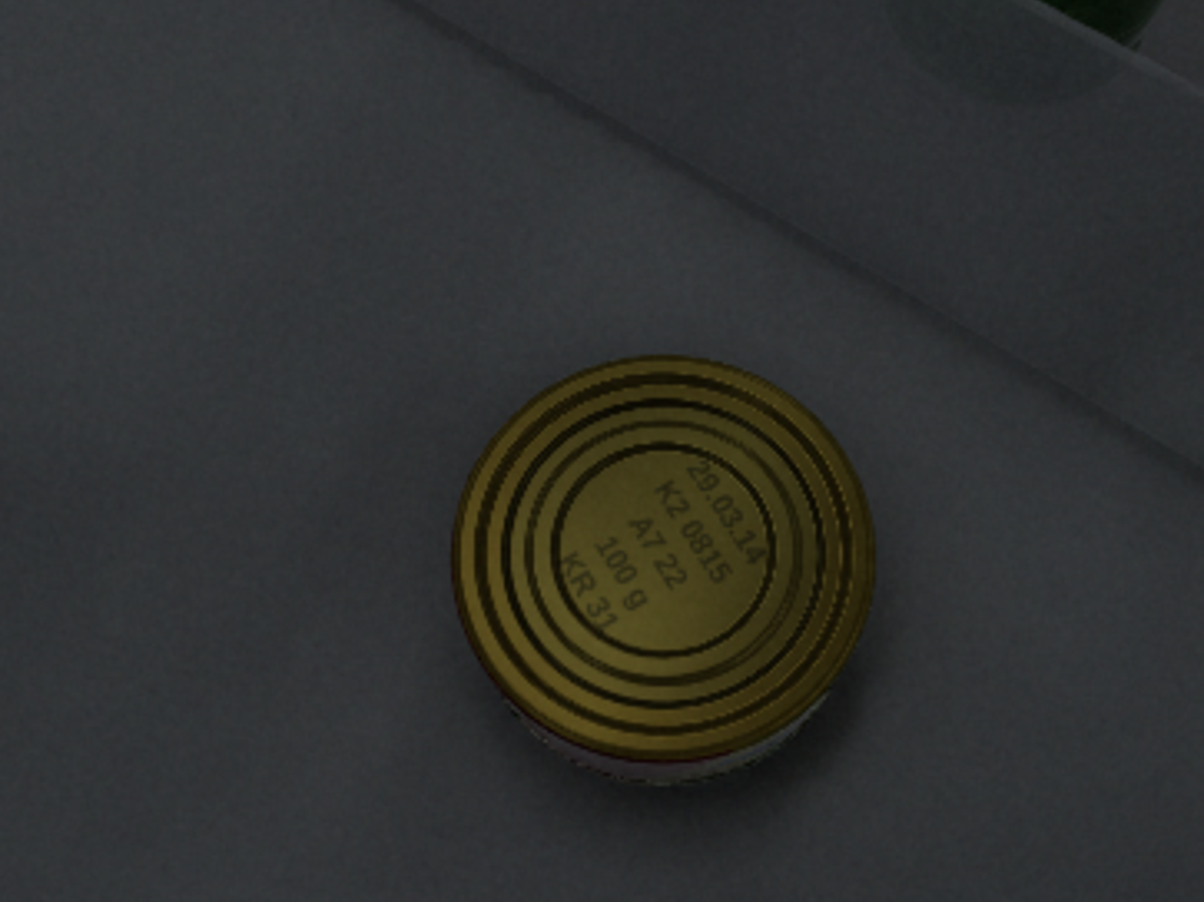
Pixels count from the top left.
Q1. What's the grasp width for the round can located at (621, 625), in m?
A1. 0.074 m, roughly.

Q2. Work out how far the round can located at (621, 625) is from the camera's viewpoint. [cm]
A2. About 19.7 cm.

